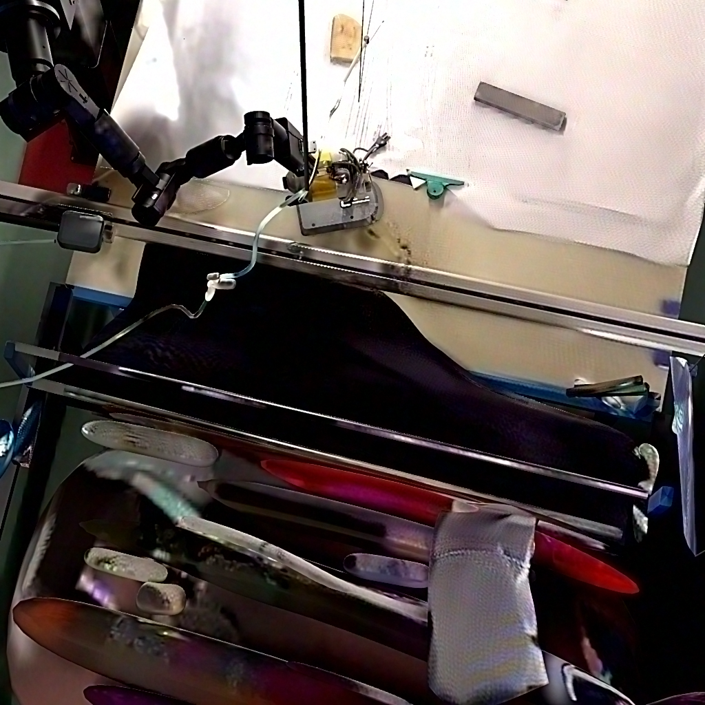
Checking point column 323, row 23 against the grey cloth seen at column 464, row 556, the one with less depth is the grey cloth seen at column 464, row 556.
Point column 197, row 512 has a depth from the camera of 4.15 metres.
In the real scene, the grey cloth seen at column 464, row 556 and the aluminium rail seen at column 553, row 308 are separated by 0.76 metres, point to point.
